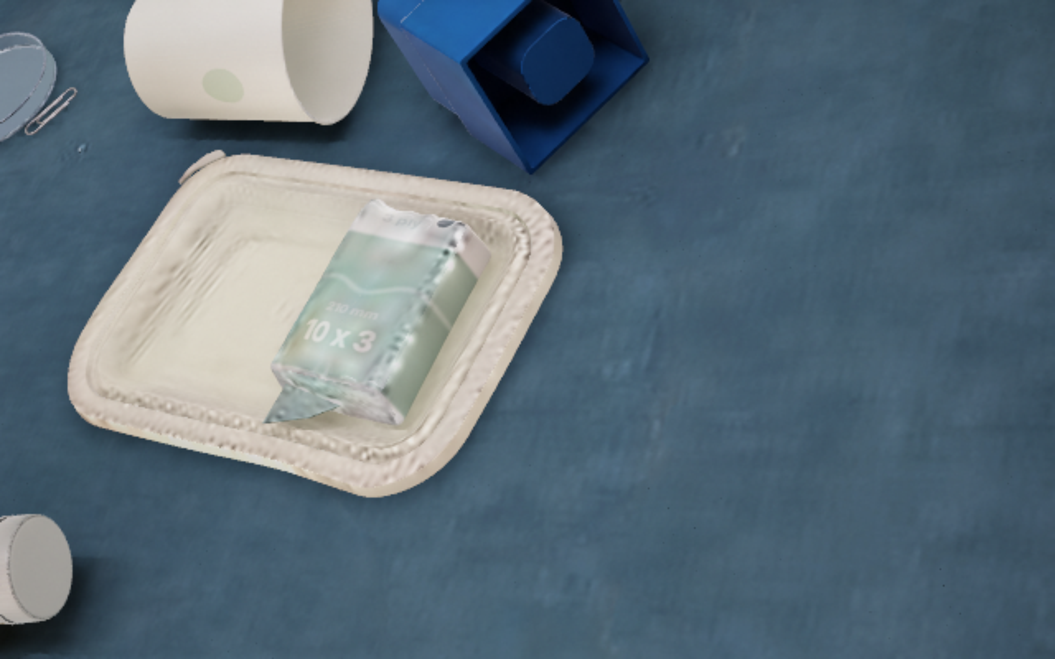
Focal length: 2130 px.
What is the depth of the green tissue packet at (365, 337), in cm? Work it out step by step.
Real size ≈ 8.0 cm
Edges: (326, 411), (432, 214)
Size in the image = √((432 - 326)² + (411 - 214)²) = 224 px
Distance from the camera = focal length × real size / size in the image = 2130 × 8.0 / 224 = 76.1 cm
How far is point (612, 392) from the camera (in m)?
0.693
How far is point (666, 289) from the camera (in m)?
0.709
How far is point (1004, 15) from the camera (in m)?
0.720
